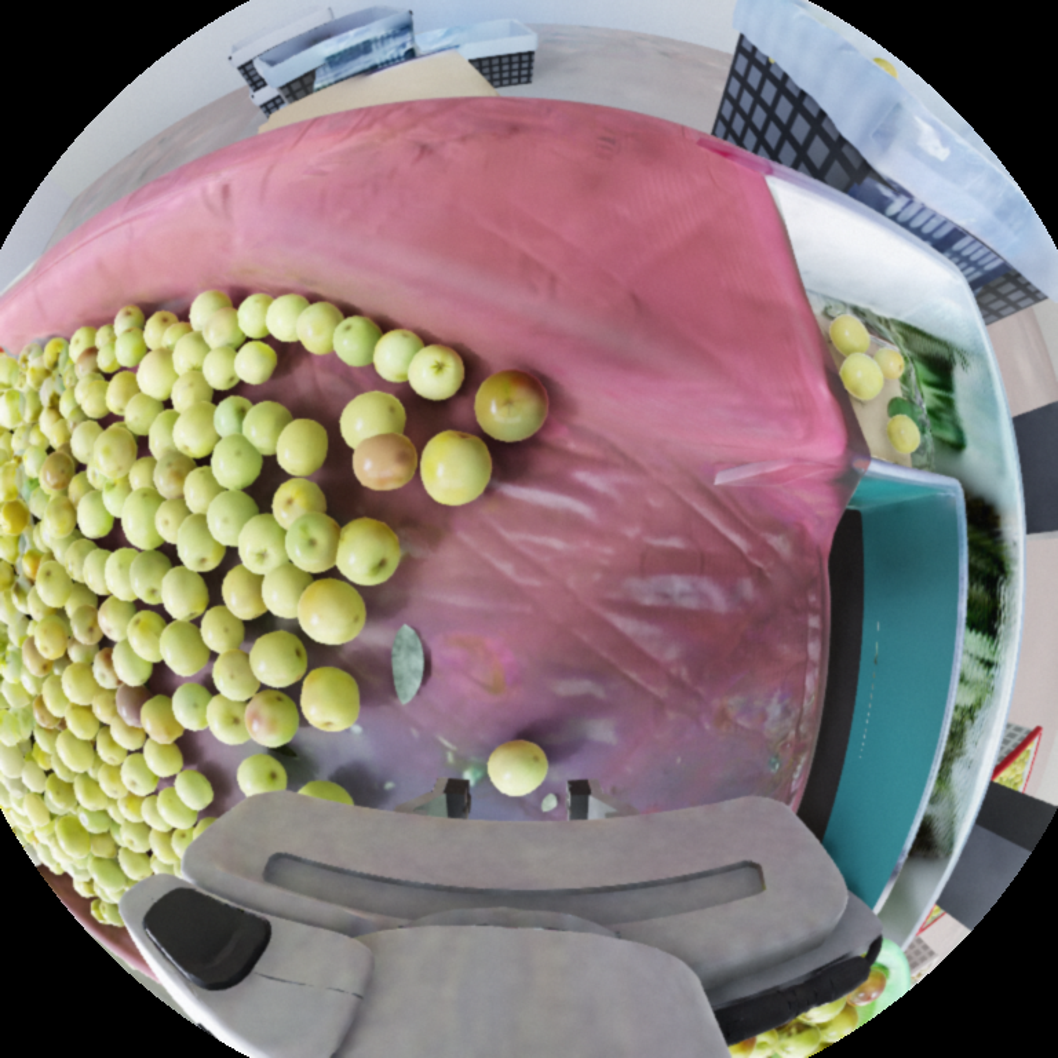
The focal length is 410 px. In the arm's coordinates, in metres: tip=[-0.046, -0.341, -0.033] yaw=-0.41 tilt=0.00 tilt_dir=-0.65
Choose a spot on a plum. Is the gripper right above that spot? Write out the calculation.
Plum: at (525, 759)
Going straight down, the gripper lands at: (519, 768)
Error right in the picture ≈ 0.003 m
Error up in the picture ≈ 0.003 m
Picture right, in the arm's axes = (cos(yaw), sin(yaw)) = (cos(-0.41), sin(-0.41)) = (0.917, -0.399)
Picture up, in the arm's axes = (-sin(yaw), cos(yaw)) = (0.399, 0.917)
Move = error right × picture right + error up × picture up = 0.003 × (0.917, -0.399) + 0.003 × (0.399, 0.917) = (0.004, 0.002) m
Target = tip + move = (-0.046, -0.341) + (0.004, 0.002) = (-0.042, -0.339) m
Length of the move = √(0.004² + 0.002²) = 0.004 m
Lined up (within 0.02 m)? 0.004 < 0.02, so yes
